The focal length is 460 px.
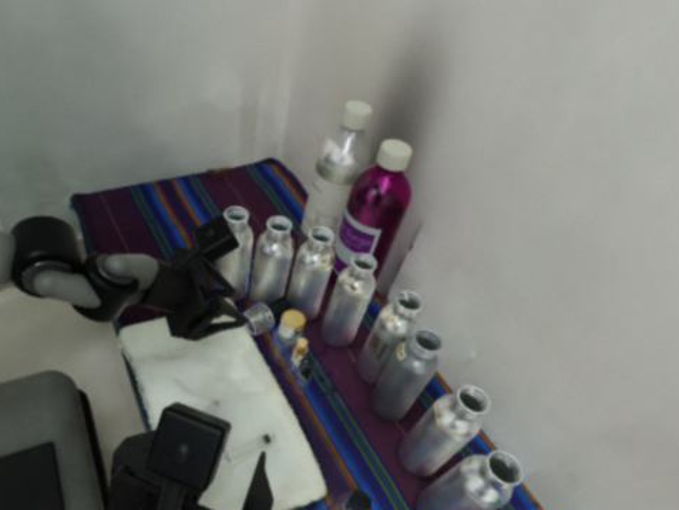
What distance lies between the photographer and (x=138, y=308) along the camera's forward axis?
0.656 m

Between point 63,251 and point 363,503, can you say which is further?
point 363,503

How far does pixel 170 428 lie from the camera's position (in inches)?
9.84

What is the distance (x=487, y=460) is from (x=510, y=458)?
0.027 meters

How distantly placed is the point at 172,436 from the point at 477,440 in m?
0.494

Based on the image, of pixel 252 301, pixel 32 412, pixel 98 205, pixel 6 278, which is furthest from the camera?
pixel 98 205

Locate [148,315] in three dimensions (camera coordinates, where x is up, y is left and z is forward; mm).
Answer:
(-92, 292, 651)

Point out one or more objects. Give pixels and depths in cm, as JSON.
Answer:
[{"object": "silver aluminum bottle", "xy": [404, 386], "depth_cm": 55.9}]

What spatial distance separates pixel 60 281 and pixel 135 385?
0.229 metres

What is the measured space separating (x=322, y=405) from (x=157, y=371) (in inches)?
9.12

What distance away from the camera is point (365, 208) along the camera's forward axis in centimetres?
66.7

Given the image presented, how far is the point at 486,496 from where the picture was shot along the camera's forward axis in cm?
44.4

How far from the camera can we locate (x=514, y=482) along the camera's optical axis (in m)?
0.441

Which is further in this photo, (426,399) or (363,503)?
(426,399)

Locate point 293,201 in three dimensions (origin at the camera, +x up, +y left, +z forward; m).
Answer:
(0.103, 0.101, 0.948)

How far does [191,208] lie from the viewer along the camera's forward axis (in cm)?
86.2

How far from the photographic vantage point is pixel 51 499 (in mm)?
464

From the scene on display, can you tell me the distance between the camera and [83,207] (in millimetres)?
797
